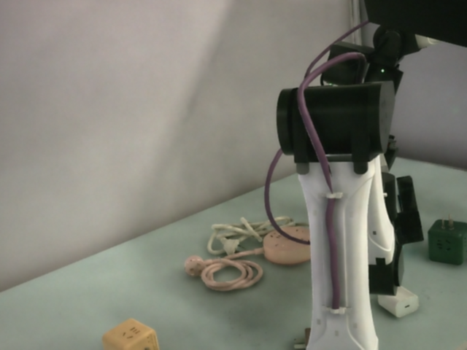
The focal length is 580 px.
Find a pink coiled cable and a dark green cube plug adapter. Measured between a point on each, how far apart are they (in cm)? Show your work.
Pink coiled cable: pixel (196, 268), depth ≈ 105.3 cm
Dark green cube plug adapter: pixel (444, 235), depth ≈ 96.3 cm
Offset across the image ≈ 42.3 cm
Depth offset = 105.3 − 96.3 = 9.0 cm
Total distance = √(offset across the image² + depth offset²) = √(42.3² + 9.0²) = 43.2 cm
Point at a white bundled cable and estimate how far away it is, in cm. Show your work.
Position in the image: (257, 227)
Opposite edges: (208, 243), (267, 228)
Apparent span = √((267 − 208)² + (243 − 228)²) = 61 px
True span ≈ 12.5 cm
Depth = focal length × true span ÷ apparent span = 580 × 12.5 ÷ 61 = 118.9 cm
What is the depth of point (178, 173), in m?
1.325
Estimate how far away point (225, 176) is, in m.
1.406
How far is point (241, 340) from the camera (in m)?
0.859
